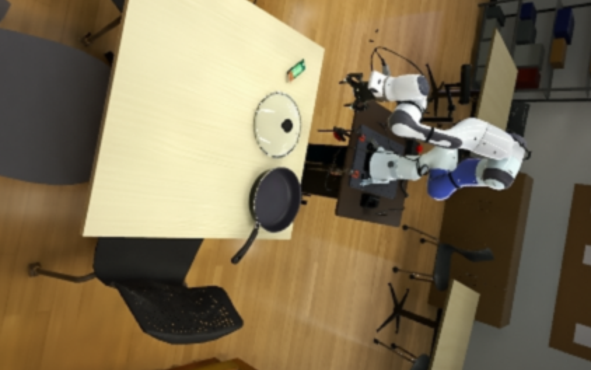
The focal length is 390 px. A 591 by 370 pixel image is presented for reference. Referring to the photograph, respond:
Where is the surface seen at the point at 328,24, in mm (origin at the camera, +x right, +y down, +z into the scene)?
(249, -1210, 2922)

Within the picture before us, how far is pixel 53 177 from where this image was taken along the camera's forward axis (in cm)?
130.1

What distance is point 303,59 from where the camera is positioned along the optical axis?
5.566 ft

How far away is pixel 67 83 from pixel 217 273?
1462 millimetres

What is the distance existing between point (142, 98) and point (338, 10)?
2.23 m

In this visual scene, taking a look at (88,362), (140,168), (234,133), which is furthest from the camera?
(88,362)

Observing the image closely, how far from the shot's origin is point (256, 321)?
2.75m

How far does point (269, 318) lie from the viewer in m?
2.84

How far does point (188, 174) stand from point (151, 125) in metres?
0.21

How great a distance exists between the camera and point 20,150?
124.3cm

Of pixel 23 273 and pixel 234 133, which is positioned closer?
pixel 234 133

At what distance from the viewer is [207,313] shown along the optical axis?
1.47m

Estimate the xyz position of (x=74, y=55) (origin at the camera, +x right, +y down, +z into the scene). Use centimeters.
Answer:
(-73.5, -43.2, 129.8)

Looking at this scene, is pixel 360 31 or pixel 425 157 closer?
pixel 425 157

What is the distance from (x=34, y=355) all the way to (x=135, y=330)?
1.486 feet

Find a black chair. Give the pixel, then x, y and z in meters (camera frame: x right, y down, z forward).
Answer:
(118, 265), at (-0.690, 0.313, 1.538)

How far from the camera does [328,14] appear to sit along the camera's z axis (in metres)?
2.91

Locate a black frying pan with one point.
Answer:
(273,203)

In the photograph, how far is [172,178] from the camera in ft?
4.37

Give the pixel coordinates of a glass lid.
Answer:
(270,135)
